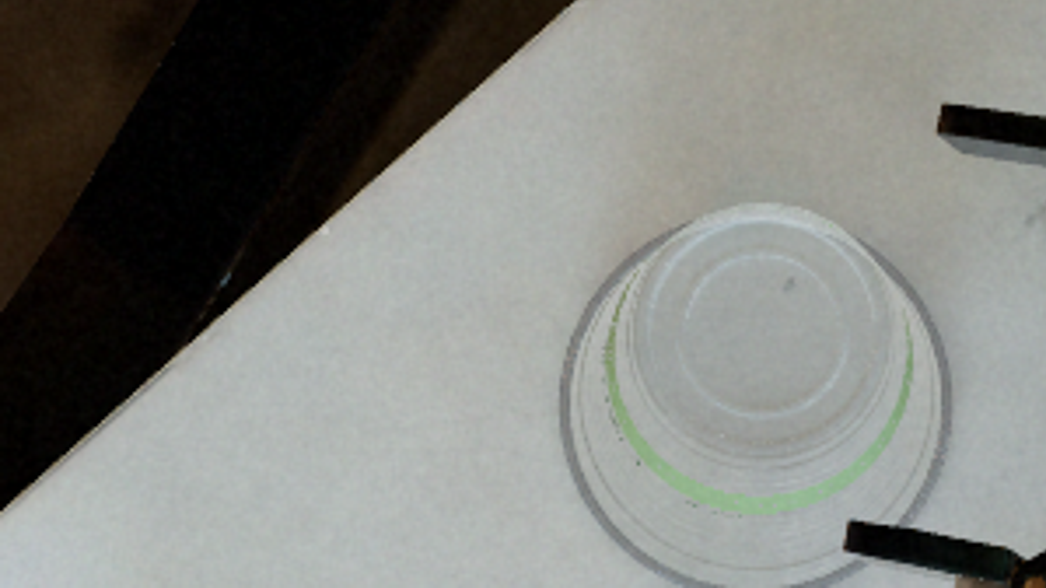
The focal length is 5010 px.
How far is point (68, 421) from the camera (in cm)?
211.3
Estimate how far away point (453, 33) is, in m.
2.26
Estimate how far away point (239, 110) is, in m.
2.12
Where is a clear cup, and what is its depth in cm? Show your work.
Pixel: (792, 463)
Endpoints: (559, 395), (950, 395)
Size in pixels = 950 - 559 = 391 px
True size ≈ 8.9 cm
Depth = focal length * true size / size in pixels = 5010 * 8.9 / 391 = 114.0 cm
